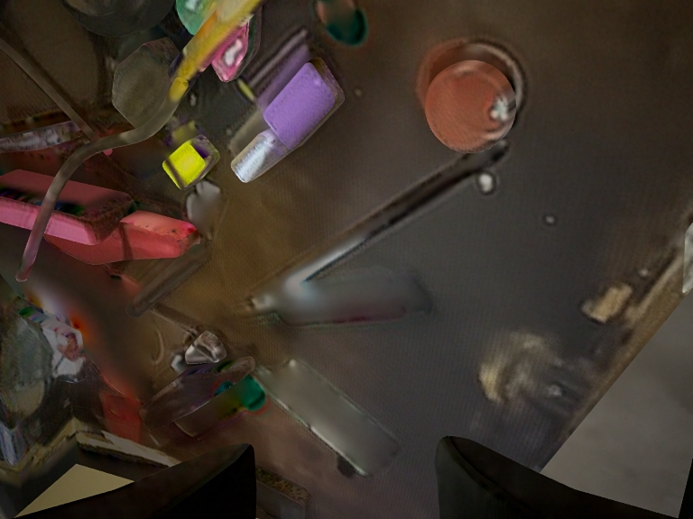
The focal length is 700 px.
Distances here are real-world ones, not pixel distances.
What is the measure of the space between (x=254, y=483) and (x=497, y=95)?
16.6 centimetres

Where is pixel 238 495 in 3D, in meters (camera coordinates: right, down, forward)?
(-0.013, 0.029, 0.086)

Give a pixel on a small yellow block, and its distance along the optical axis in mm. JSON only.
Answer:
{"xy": [195, 168], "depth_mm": 315}

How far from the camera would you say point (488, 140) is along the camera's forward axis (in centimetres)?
23.7

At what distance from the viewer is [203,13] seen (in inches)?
10.97

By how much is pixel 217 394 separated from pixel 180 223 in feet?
0.33

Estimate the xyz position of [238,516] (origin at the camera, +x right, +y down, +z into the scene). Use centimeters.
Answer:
(-1.3, 3.2, 8.6)

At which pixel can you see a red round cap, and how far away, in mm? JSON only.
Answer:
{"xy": [466, 111], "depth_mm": 237}

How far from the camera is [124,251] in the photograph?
0.36m

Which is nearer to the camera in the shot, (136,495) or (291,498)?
(136,495)

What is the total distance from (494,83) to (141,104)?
0.16 meters

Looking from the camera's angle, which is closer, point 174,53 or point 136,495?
point 136,495

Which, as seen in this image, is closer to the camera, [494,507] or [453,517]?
[494,507]

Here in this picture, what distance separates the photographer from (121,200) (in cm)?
36.1

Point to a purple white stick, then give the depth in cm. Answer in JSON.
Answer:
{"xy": [291, 104], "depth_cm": 27.5}

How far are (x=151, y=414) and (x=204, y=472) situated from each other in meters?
0.38

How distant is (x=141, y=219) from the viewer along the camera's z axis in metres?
0.35

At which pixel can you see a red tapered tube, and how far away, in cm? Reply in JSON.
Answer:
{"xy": [133, 239], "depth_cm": 35.6}

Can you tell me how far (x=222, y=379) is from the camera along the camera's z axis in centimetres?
37.8

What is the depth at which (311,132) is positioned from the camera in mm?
280

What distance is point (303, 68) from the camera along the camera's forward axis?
0.27m
